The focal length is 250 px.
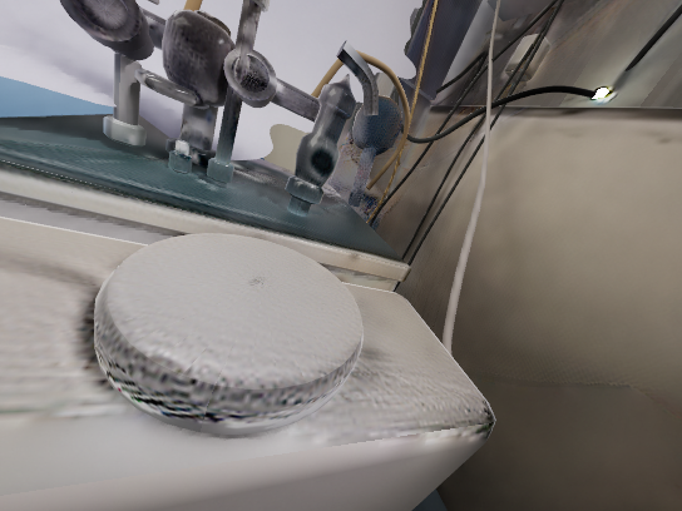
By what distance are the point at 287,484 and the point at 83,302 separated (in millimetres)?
122

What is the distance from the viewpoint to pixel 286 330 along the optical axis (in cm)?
11.5

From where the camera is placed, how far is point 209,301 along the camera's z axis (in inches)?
4.46

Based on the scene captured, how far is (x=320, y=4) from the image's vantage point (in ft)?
1.540

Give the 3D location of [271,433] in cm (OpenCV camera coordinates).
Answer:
(-2.8, 7.3, 9.7)

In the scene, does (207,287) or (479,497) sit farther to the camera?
(479,497)

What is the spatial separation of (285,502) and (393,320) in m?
0.135

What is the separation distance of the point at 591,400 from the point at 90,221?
80.1cm

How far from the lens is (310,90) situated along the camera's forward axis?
0.475 metres

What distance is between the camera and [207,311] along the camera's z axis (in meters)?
0.108

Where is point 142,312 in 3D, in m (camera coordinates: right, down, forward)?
(-0.076, 0.023, 0.096)

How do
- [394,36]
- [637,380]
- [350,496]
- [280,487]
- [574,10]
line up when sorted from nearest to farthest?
[280,487], [350,496], [637,380], [394,36], [574,10]

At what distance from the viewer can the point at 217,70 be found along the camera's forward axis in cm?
23.1

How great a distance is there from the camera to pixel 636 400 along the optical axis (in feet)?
1.352

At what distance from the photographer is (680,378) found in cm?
37.9

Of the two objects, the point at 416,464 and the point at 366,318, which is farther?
the point at 366,318

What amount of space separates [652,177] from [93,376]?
2.661 feet
